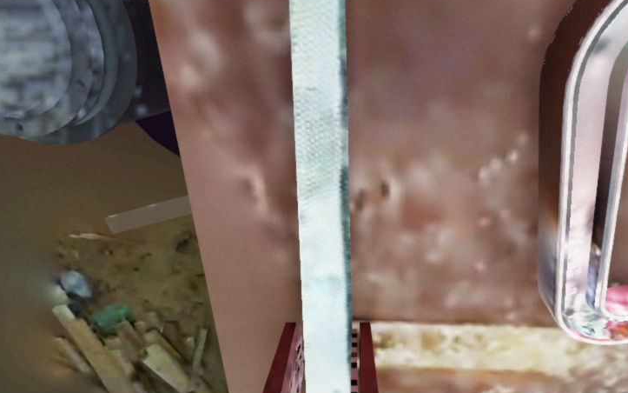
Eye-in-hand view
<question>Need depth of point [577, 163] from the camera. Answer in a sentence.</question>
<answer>In this image, the depth of point [577, 163] is roughly 7.4 centimeters.</answer>
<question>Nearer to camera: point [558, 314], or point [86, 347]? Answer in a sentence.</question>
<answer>From the camera's viewpoint, the closer of point [558, 314] and point [86, 347] is point [558, 314].</answer>
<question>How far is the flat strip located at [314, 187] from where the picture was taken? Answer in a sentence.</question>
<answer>The estimated depth of the flat strip located at [314, 187] from the camera is 10.1 centimeters.</answer>
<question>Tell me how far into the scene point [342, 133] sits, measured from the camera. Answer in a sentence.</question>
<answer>Seen from the camera, point [342, 133] lies at a depth of 9.3 centimeters.</answer>
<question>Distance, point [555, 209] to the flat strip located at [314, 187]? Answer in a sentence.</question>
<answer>A straight line from point [555, 209] to the flat strip located at [314, 187] would be 6.7 centimeters long.</answer>
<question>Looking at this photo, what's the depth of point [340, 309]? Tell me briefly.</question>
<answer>Point [340, 309] sits 12.1 centimeters from the camera.</answer>
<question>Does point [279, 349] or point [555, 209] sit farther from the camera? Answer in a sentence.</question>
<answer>As for point [279, 349] and point [555, 209], the farther away is point [279, 349].</answer>
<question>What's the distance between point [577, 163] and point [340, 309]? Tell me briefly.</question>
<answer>Straight-line distance, point [577, 163] to point [340, 309]: 8.7 centimeters.</answer>
